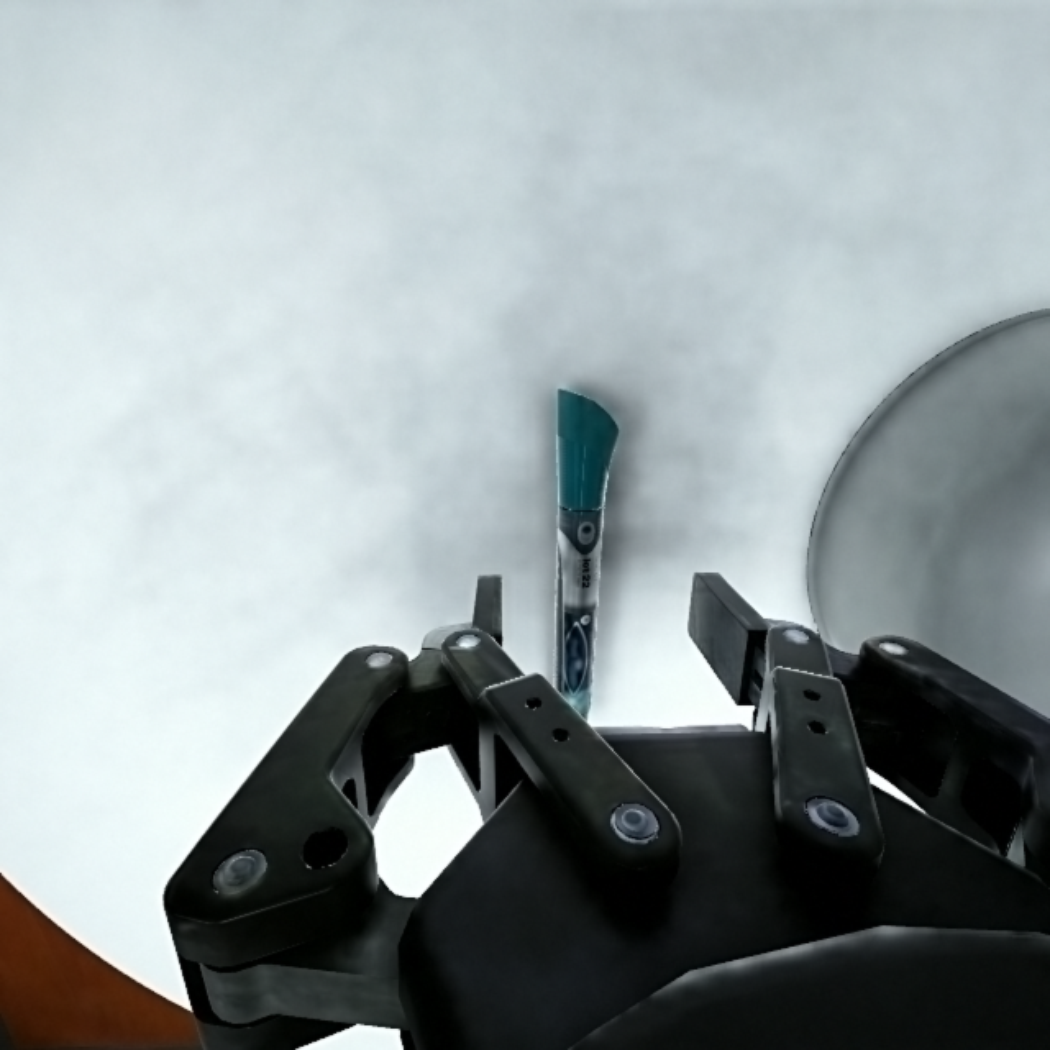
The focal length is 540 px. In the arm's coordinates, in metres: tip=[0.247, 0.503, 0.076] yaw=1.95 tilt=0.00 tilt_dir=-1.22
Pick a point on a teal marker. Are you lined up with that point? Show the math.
Teal marker: at (579, 643)
Going straight down, the gripper lands at: (583, 566)
Offset right in the picture ≈ 0.000 m
Offset up in the picture ≈ -0.031 m
Picture right, in the arm's axes = (cos(yaw), sin(yaw)) = (cos(1.95), sin(1.95)) = (-0.370, 0.929)
Picture up, in the arm's axes = (-sin(yaw), cos(yaw)) = (-0.929, -0.370)
Move = offset right × picture right + offset up × picture up = 0.000 × (-0.370, 0.929) + (-0.031) × (-0.929, -0.370) = (0.029, 0.011) m
Target = tip + move = (0.247, 0.503) + (0.029, 0.011) = (0.276, 0.514) m
Length of the move = √(0.029² + 0.011²) = 0.031 m
Lined up (within 0.02 m)? 0.031 ≥ 0.02, so no
